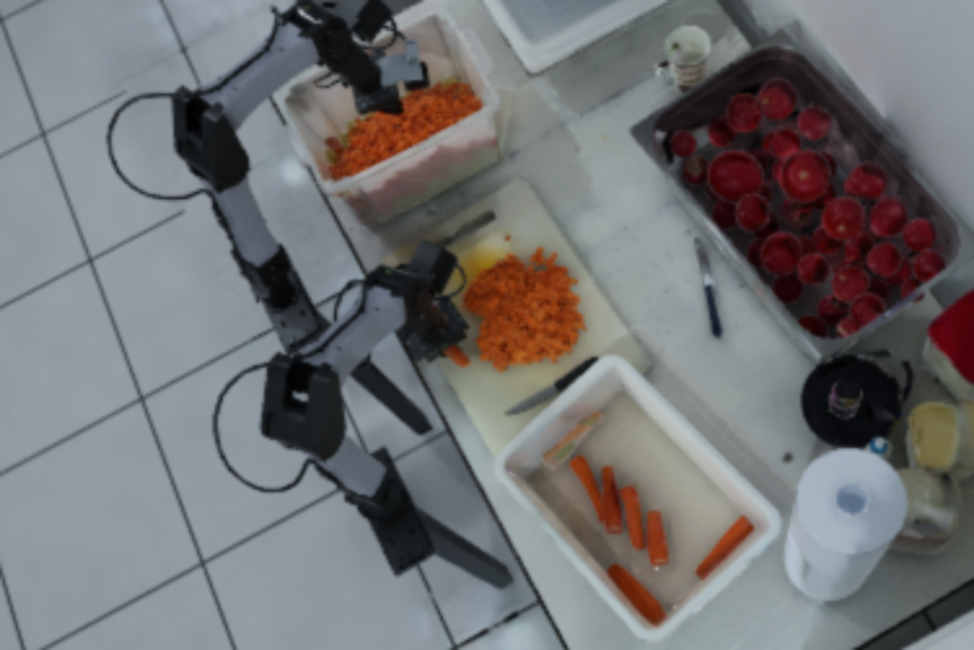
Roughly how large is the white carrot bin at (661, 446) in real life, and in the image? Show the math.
Real size ≈ 39.9 cm
Edges: (550, 404), (721, 590)
Size in pixels = √((721 - 550)² + (590 - 404)²) = 253 px
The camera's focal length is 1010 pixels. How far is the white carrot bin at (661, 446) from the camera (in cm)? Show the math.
Distance from the camera = focal length · real size / size in pixels = 1010 · 39.9 / 253 = 159.3 cm
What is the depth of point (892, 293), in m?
1.70
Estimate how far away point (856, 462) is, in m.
1.20
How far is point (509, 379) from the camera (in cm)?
173.4
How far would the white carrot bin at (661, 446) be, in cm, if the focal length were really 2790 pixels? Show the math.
Distance from the camera = focal length · real size / size in pixels = 2790 · 39.9 / 253 = 440.0 cm
